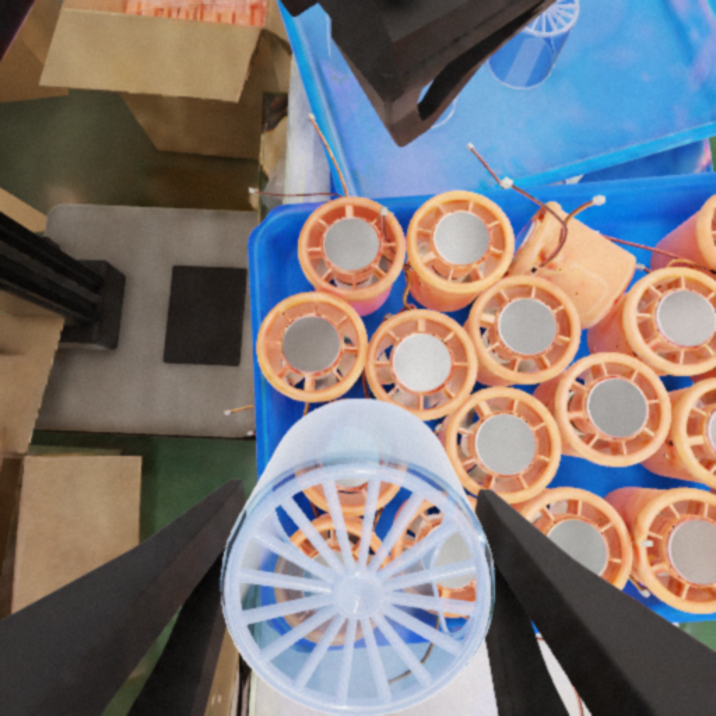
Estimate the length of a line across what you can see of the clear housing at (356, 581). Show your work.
Actual size ≈ 6.3 cm
Edges: (285, 434), (416, 705)
Size in pixels = sqrt((416 - 285)^2 + (705 - 434)^2) = 301 px
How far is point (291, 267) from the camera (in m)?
0.320
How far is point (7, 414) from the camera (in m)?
0.819
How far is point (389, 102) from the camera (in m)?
0.108
